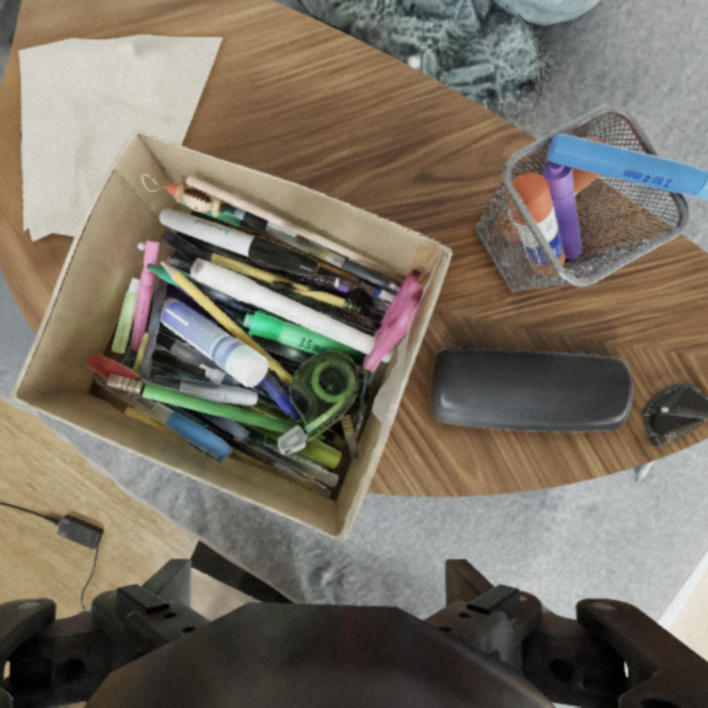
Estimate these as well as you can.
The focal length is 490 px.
1. How far the fingers are from the surface at (214, 90) (cm)? Answer in a sentence.
I estimate 42.0 cm.
2. What's the along-axis gap between the gripper tips and the grey marker at (194, 389) (cm)? Tell me briefly.
Still 16.1 cm.
3. Estimate the vertical offset, in the gripper's own frame, from the end-effector axis to the green correction roller at (331, 391). (Unit: cm) Answer in a sentence.
Go 7.5 cm up.
